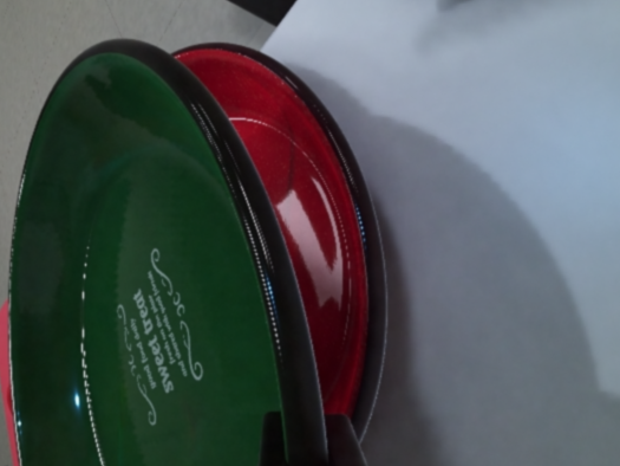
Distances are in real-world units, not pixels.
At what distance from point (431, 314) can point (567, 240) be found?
5.8cm

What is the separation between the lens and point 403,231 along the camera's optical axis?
0.680ft

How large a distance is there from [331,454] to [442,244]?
0.121m

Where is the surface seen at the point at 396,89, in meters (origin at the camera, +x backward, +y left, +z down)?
(-0.206, -0.037, -0.063)

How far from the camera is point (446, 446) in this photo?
199mm

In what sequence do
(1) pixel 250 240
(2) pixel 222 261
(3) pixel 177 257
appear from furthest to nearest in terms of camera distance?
(3) pixel 177 257
(2) pixel 222 261
(1) pixel 250 240

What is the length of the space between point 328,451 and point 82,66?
5.73 inches

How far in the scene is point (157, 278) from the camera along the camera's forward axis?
0.590 ft

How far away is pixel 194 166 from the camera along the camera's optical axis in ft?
0.515

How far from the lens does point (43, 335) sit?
241 mm

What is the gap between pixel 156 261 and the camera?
180 mm

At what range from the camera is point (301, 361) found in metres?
0.086

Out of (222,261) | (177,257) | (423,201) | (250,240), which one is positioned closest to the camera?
(250,240)

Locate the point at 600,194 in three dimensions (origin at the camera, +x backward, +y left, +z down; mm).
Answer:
(-162, -93, -13)

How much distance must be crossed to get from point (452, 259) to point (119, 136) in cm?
14.4

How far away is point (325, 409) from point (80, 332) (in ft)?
0.427

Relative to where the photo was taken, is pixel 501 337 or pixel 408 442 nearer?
pixel 501 337

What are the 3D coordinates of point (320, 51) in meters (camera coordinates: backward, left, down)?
(-0.231, -0.005, -0.091)

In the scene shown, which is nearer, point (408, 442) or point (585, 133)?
point (585, 133)

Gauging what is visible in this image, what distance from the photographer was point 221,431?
0.151m

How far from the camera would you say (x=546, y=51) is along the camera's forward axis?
0.169 metres

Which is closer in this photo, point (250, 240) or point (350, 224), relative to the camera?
point (250, 240)

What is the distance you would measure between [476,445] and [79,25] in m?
1.853
